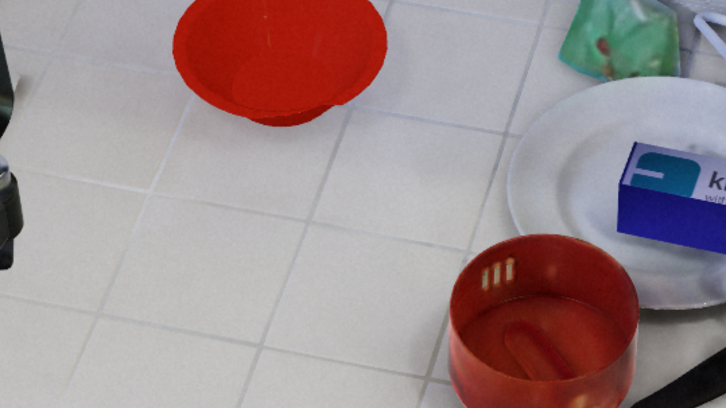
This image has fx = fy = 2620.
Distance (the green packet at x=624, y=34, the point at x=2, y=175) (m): 0.83
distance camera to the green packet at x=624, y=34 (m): 1.87
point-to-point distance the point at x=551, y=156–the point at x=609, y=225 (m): 0.07
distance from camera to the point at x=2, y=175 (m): 1.11
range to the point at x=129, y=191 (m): 1.80
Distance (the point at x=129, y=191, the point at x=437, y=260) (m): 0.22
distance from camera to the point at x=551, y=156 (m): 1.79
